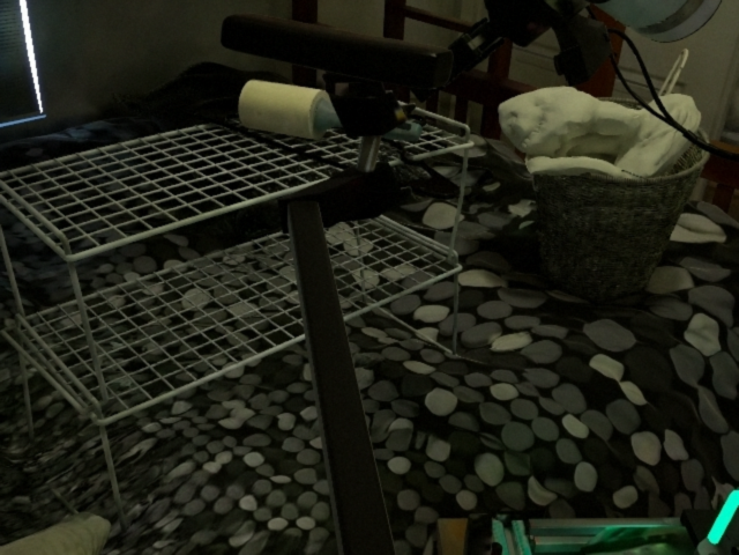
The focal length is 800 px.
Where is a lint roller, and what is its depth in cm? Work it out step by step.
Position in the image: (290, 106)
Edge pixels: (287, 134), (295, 85)
Span in pixels = √((295 − 287)² + (134 − 85)²) = 50 px
Real span ≈ 6.0 cm
Distance = focal length × real span / span in pixels = 800 × 6.0 / 50 = 96.0 cm
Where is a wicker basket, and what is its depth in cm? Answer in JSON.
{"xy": [582, 283], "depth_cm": 136.8}
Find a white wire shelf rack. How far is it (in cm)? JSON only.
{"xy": [94, 416], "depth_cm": 82.2}
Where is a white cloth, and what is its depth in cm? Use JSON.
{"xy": [643, 149], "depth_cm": 121.5}
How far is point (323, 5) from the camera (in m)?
2.551
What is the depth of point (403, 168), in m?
1.612
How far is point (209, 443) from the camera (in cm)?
99.0
